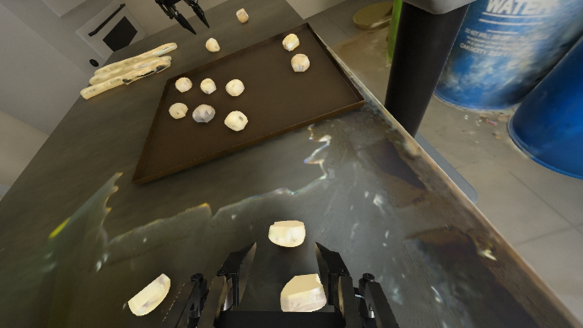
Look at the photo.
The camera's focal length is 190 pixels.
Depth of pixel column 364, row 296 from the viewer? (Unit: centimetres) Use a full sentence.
Measured from the camera, pixel column 364, row 296 is 9.8 cm away.
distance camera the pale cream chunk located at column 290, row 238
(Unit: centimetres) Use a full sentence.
Relative to the camera, the pale cream chunk located at column 290, row 238 sits at a depth of 20.1 cm.
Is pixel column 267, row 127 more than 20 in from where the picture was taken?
no
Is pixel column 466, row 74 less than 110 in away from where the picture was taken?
yes
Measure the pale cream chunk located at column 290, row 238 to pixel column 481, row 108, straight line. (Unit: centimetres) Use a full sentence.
The distance from the pale cream chunk located at column 290, row 238 to pixel column 481, row 108 is 175.9 cm.
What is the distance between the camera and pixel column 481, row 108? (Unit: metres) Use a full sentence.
Along the camera's viewing axis, pixel column 481, row 108 is 1.312 m out.
